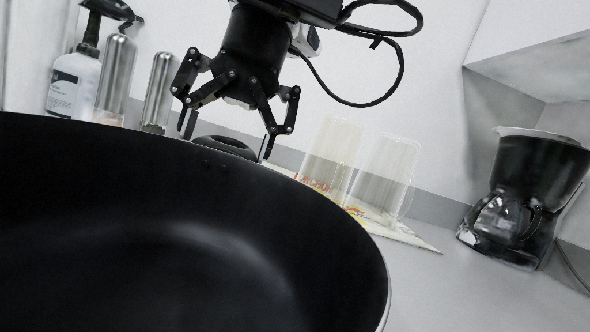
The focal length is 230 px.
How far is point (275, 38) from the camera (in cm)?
25.6
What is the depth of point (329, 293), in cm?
16.5
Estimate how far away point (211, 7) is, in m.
0.60
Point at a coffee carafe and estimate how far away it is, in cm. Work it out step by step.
Pixel: (495, 223)
Endpoints: (496, 243), (517, 201)
Apparent size = √((517 - 496)² + (243 - 201)²) = 47 px
Actual size ≈ 11.9 cm
Depth = focal length · actual size / apparent size = 230 · 11.9 / 47 = 58.2 cm
